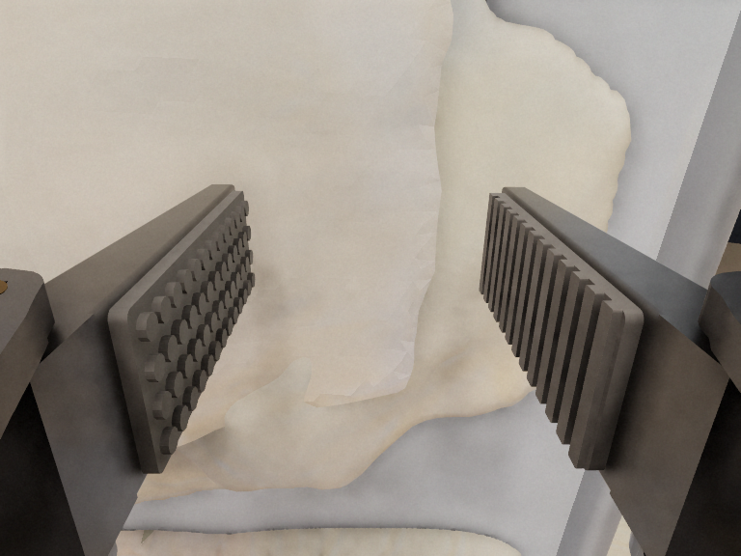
Looking down the gripper's axis, the fingertips are behind the spot at pixel x=395, y=260 by three centimetres.
Relative to where the gripper currently aims, the spot at pixel x=178, y=123 lies five centimetres left and two centimetres up.
Pointing the fingers straight at the spot at pixel x=125, y=18 calls for a shift of six centimetres left and four centimetres up.
The forward distance from the fingertips along the tool axis to the spot at pixel x=125, y=18 is three centimetres.
The spot at pixel x=178, y=123 lies ahead of the gripper tips, along the gripper axis, by three centimetres.
